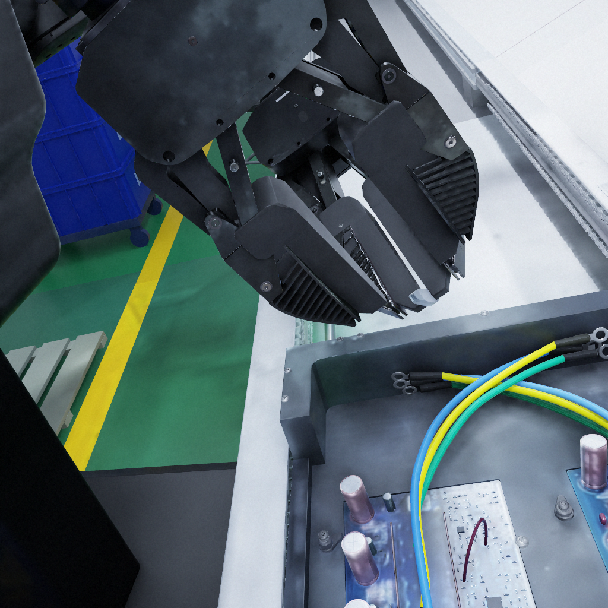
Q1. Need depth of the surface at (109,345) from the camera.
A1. about 2102 mm

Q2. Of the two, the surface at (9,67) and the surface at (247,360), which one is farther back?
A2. the surface at (247,360)

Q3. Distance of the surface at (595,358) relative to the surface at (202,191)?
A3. about 321 mm

